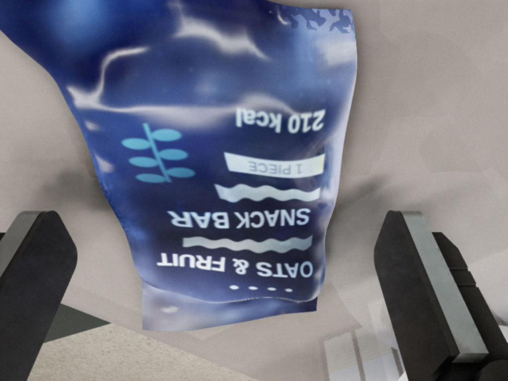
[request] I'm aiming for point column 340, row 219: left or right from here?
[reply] Right
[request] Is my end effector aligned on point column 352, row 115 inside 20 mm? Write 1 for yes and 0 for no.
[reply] 0
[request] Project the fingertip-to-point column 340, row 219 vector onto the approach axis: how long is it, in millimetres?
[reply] 11 mm
